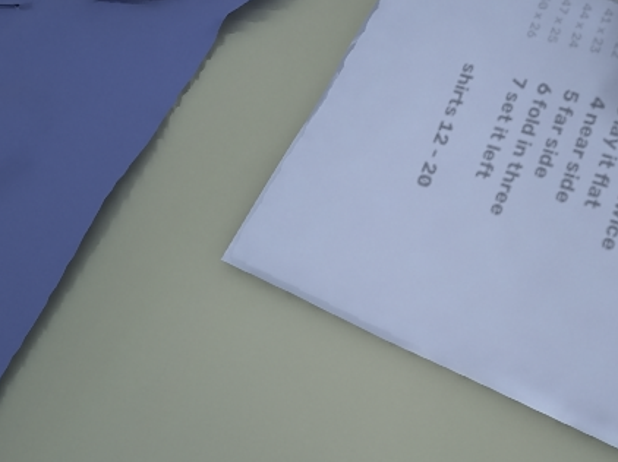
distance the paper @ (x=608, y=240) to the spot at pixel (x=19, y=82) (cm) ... 33.3
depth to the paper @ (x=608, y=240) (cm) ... 19.5
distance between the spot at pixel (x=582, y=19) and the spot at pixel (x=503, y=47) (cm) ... 3.6
